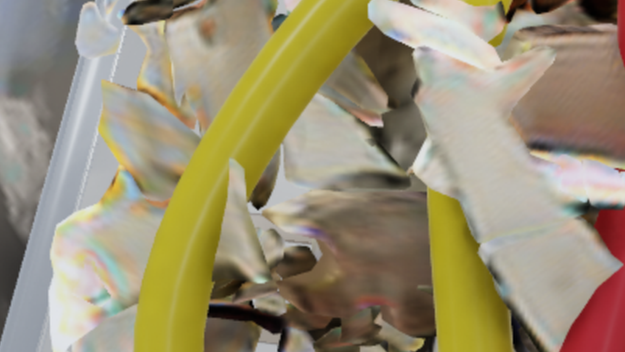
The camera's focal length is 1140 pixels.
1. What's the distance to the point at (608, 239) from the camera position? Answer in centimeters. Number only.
14.8
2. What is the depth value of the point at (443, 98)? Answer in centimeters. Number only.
13.8
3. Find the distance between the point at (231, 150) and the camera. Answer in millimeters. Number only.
157
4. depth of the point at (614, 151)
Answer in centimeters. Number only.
15.0
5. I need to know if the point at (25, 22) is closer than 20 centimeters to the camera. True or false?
false
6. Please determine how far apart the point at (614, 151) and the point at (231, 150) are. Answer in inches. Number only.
2.0
